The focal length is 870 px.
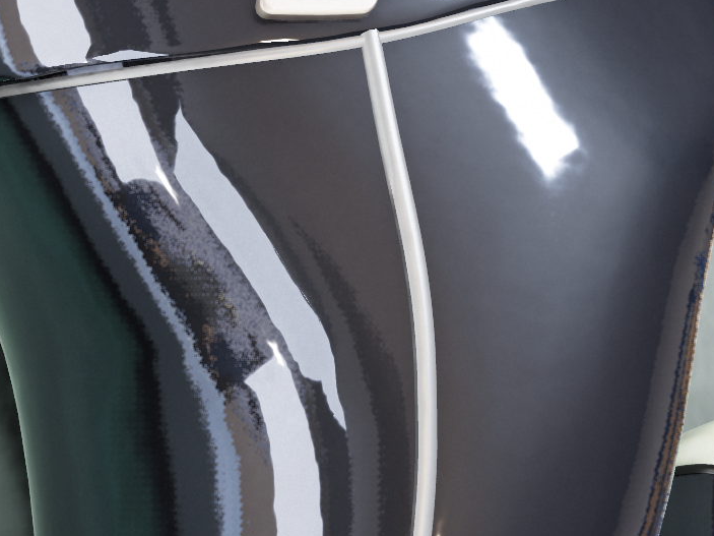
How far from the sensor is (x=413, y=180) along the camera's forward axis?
9.5 centimetres

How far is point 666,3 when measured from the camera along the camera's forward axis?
11.2 centimetres

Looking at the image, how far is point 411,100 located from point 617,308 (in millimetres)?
33

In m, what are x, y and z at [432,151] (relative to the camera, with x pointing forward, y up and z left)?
(0.096, 0.013, -0.008)

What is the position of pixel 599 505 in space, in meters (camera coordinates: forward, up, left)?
(0.095, -0.026, -0.026)

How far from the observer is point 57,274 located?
0.10 meters

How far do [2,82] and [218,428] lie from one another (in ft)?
0.15

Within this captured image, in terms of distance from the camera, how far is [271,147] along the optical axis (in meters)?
0.09

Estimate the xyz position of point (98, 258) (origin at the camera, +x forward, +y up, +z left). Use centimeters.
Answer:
(9.9, 0.1, 3.0)

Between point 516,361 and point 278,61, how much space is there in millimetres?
42

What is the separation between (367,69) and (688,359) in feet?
0.17

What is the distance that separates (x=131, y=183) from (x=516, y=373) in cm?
4.7

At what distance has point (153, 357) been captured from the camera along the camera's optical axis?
100 mm

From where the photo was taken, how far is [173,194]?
0.10 m

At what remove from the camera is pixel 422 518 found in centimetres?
8.8

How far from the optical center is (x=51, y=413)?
11.0 cm

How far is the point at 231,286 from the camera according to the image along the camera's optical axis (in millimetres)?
95

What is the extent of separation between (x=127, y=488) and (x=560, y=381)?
0.169ft
